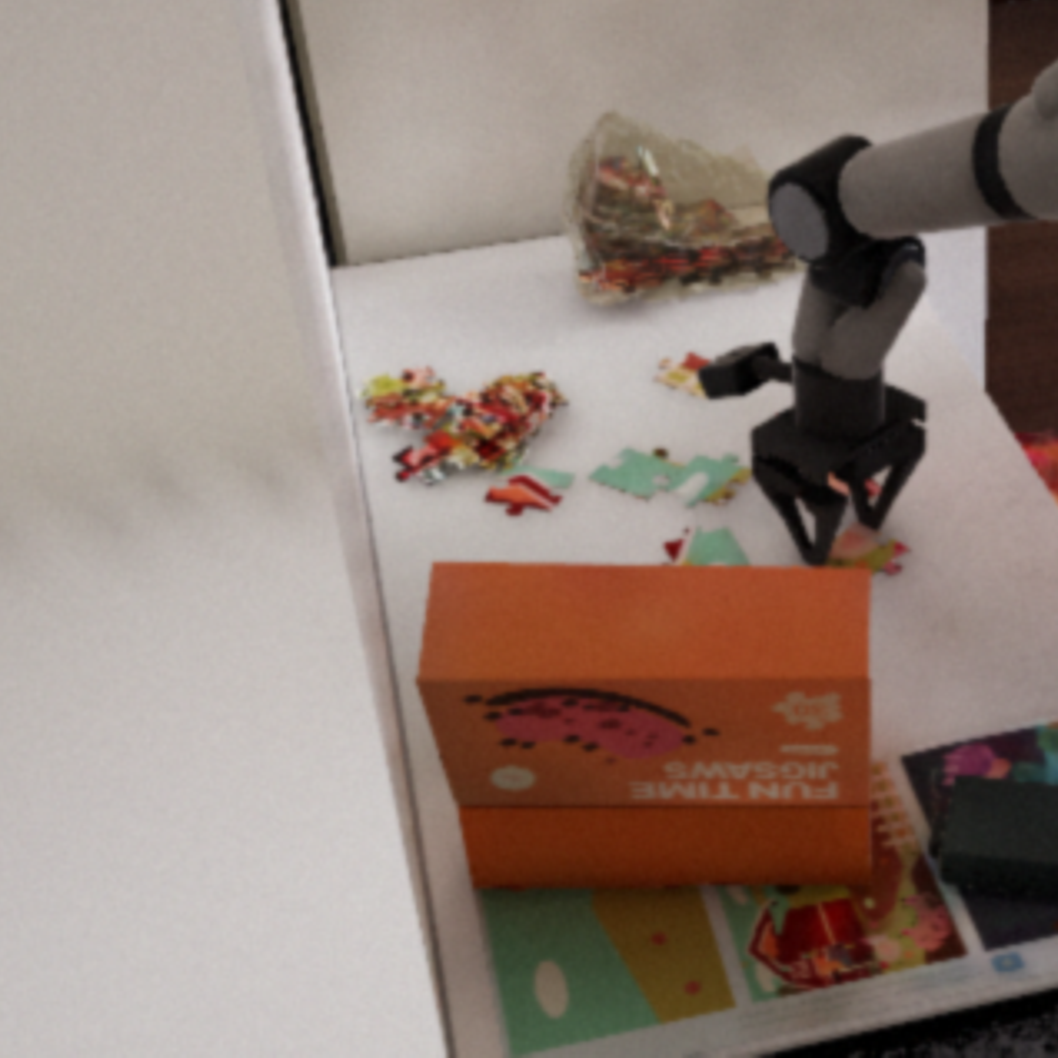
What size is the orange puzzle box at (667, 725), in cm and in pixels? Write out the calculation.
Actual span ≈ 21.8 cm
Endpoints: (429, 725), (871, 725)
Apparent span = 871 - 429 = 442 px
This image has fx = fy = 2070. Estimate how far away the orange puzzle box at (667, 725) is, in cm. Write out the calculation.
Distance from the camera = focal length × actual span / apparent span = 2070 × 21.8 / 442 = 102.1 cm
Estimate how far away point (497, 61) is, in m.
1.652
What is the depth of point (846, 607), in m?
1.004
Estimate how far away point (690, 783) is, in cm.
106.8
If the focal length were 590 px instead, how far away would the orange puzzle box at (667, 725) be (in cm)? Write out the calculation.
Distance from the camera = focal length × actual span / apparent span = 590 × 21.8 / 442 = 29.1 cm
